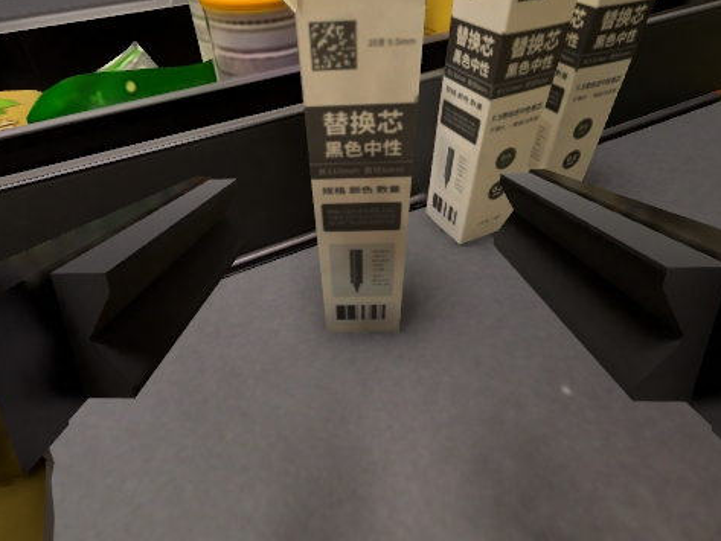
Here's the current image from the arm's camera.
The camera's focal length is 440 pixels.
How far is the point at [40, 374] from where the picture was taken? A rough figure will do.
About 2 inches
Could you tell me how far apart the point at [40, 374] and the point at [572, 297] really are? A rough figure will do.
About 3 inches
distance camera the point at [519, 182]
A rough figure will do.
About 4 inches
